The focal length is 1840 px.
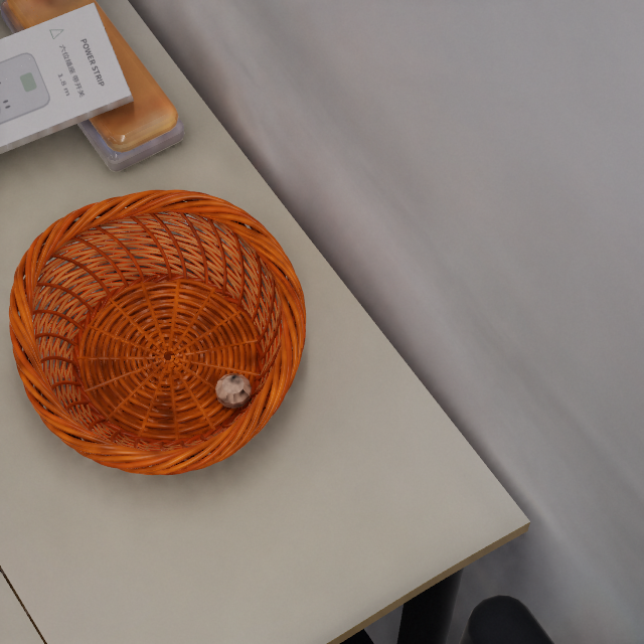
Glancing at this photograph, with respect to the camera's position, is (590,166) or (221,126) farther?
(221,126)

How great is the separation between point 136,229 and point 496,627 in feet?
1.694

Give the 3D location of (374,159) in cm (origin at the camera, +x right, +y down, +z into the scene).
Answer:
(4.6, -14.1, 159.9)

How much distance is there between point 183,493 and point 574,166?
53.8 centimetres

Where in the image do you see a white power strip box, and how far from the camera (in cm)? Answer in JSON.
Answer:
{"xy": [48, 86], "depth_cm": 174.0}

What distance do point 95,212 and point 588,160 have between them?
1.931 ft

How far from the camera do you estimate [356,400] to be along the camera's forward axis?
5.572 ft

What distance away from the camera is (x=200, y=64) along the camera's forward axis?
1.893m

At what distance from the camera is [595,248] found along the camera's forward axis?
1312 mm

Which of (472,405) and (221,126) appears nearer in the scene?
(472,405)

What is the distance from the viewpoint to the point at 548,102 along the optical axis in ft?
4.166

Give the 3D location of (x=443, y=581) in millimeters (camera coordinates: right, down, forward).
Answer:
(111, 237, 1686)

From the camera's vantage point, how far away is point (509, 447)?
1.641 metres

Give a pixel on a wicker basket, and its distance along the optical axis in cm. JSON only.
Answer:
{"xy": [184, 325], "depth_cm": 172.6}

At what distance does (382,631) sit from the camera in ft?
7.618

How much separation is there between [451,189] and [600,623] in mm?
435

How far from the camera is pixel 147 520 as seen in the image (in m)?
1.631

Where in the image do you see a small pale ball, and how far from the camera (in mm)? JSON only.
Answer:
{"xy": [233, 396], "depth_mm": 1660}

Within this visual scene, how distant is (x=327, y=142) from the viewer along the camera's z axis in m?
1.679

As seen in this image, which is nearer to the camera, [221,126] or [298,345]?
[298,345]
